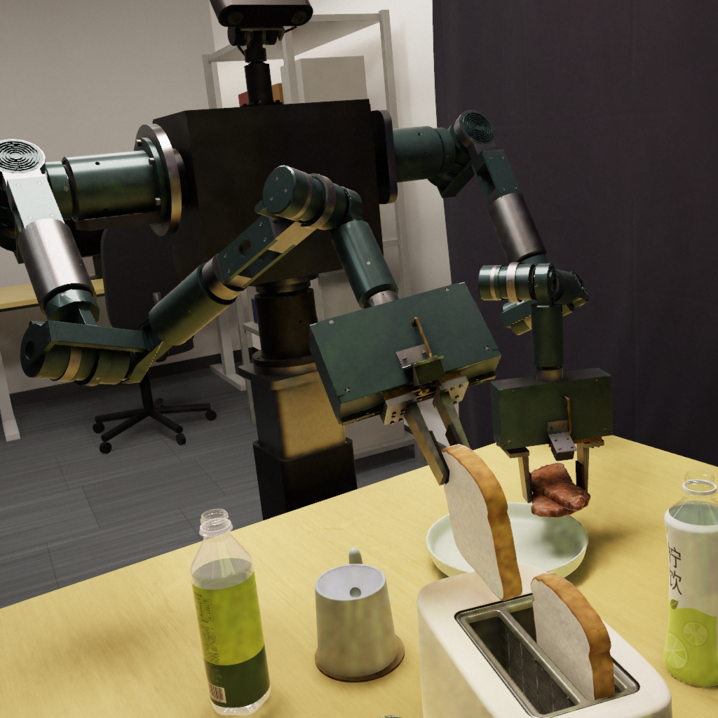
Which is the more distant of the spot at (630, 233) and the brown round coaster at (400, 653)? spot at (630, 233)
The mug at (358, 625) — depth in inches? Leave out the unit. 33.7
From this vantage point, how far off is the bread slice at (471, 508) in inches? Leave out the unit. 25.5
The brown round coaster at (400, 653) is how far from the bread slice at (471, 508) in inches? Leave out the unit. 13.0
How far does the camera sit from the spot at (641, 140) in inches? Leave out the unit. 71.7
